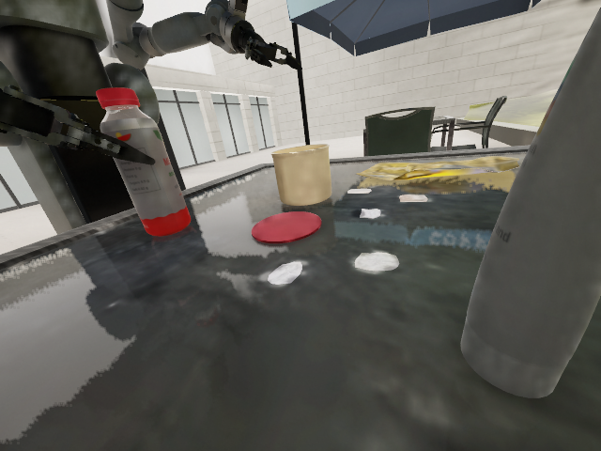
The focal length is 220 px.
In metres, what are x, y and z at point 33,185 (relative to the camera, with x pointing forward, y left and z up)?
(0.435, 0.520, 0.078)

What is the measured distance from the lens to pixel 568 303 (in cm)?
7.0

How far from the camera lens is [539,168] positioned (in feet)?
0.202

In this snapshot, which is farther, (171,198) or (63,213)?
(63,213)

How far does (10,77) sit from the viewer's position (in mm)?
330

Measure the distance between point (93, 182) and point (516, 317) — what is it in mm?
615

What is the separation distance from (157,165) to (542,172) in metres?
0.337

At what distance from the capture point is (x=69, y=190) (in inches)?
16.69

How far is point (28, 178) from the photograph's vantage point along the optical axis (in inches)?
16.99

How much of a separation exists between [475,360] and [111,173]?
2.025 feet

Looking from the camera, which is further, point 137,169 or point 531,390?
point 137,169

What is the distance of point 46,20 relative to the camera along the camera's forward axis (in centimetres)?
34.7

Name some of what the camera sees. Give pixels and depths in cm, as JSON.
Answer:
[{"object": "plastic drink bottle", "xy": [151, 197], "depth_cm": 28.5}, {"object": "crumpled yellow sheet", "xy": [502, 163], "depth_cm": 36.0}, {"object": "cream mug", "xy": [296, 173], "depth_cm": 32.5}, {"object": "red round coaster", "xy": [287, 224], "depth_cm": 28.7}, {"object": "dark green chair", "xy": [420, 124], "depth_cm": 169.0}]

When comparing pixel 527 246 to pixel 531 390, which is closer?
pixel 527 246

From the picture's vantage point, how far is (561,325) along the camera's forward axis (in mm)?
74

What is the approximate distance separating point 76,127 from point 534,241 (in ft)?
1.102

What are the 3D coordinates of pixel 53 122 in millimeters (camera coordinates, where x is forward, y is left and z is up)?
(227, 250, 104)

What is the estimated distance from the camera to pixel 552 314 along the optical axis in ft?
0.240
